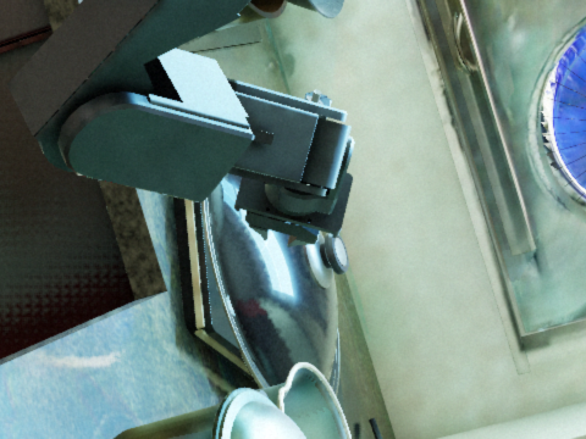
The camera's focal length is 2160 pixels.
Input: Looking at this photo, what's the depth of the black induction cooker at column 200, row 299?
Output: Somewhere near 2.22 m.
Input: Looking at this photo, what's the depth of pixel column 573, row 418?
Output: Somewhere near 2.60 m.
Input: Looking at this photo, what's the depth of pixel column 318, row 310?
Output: Somewhere near 2.38 m.
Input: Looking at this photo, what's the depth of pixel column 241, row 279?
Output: Somewhere near 2.28 m.
